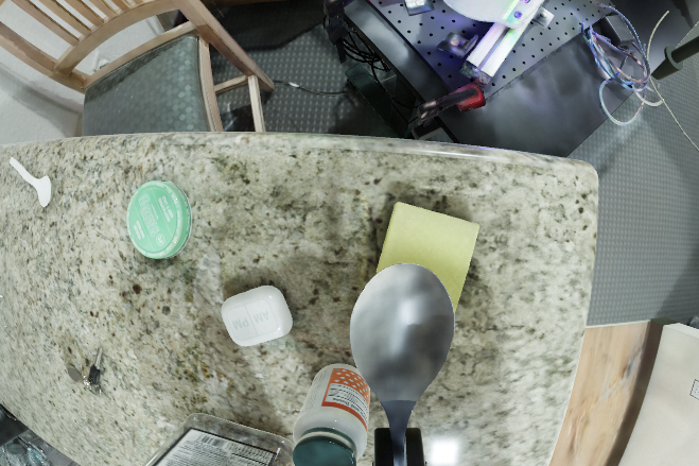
gripper tip distance to the white pill box seen at <241, 320>: 17.8 cm
